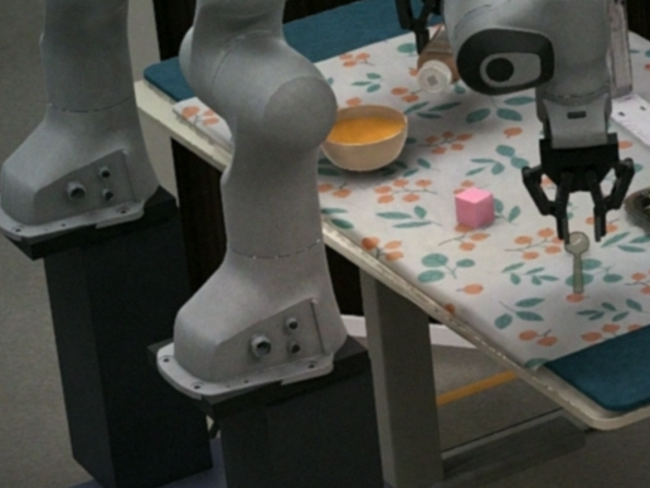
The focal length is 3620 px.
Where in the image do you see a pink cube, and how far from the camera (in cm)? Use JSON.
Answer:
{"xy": [481, 204], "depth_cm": 444.5}

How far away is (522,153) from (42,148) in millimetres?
615

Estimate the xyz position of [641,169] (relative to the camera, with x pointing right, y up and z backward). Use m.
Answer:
(0.399, 0.094, -4.556)

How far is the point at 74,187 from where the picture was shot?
4501mm

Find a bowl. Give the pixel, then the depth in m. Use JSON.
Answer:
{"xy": [373, 129], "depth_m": 4.632}

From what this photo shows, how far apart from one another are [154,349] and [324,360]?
210mm

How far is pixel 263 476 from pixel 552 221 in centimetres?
51.9

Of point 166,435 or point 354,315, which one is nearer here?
point 166,435

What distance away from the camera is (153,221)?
4563 mm

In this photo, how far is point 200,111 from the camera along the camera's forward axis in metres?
4.838

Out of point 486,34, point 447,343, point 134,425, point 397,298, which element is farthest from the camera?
point 447,343

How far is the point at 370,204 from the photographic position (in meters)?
4.541

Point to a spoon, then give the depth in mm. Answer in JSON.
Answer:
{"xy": [580, 247], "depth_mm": 4381}

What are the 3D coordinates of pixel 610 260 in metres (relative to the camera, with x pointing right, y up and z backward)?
(0.343, -0.020, -4.347)

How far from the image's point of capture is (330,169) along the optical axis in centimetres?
464.3

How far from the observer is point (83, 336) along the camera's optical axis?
463.7cm

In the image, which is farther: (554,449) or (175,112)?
(554,449)

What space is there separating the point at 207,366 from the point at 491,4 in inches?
20.69

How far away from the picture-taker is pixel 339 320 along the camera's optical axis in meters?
4.186

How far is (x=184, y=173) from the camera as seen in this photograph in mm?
5675
